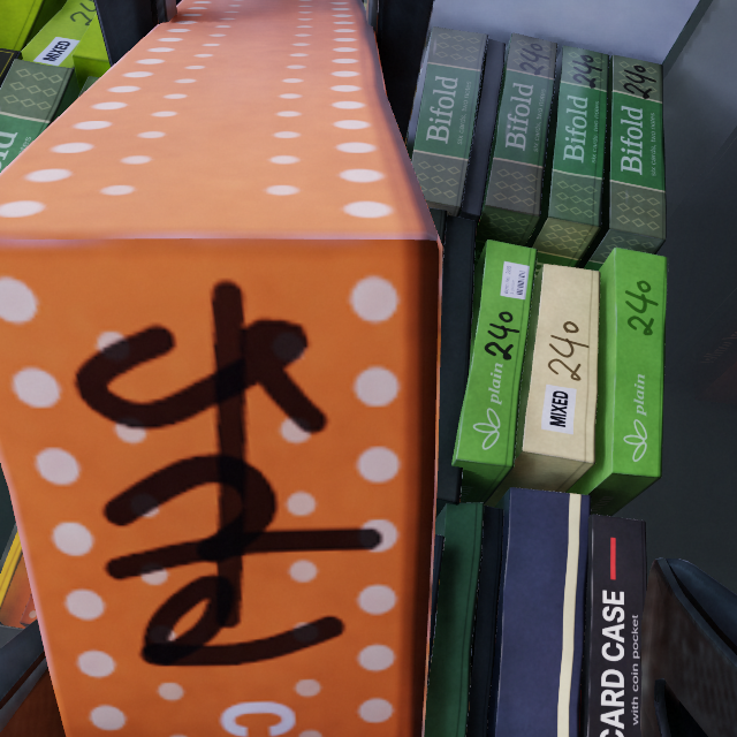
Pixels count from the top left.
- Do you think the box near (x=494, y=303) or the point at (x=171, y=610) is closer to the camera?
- the point at (x=171, y=610)
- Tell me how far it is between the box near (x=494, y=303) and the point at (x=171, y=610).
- 34.9 cm
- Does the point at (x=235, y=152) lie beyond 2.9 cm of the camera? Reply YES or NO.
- YES
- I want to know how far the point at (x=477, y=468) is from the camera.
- 36.3 cm
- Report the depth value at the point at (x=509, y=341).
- 38.9 cm
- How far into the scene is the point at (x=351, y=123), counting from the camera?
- 6.9 cm
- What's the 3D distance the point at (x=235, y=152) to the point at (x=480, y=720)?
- 30.3 cm
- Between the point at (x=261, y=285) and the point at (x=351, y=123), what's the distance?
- 2.5 cm
